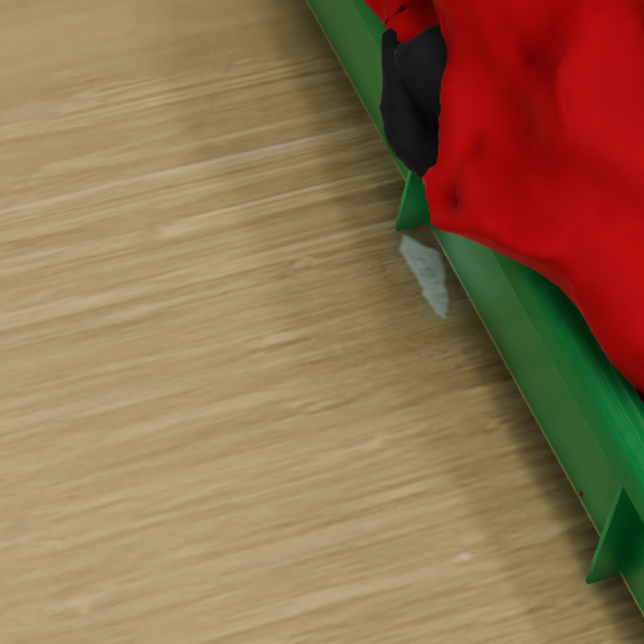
### Distance of the spot at (x=329, y=89) from the lens?
A. 683 millimetres B. 2373 millimetres C. 1035 millimetres D. 1567 millimetres
C

### Depth estimate for the spot at (x=325, y=453), please.
A. 955 millimetres B. 2924 millimetres C. 545 millimetres D. 1671 millimetres
A

### How far is it from the spot at (x=329, y=89) over to the spot at (x=325, y=453)?
A. 218 millimetres B. 130 millimetres
B

### how far away is the spot at (x=497, y=63) from the camera in this shot
A. 906 millimetres B. 502 millimetres
A

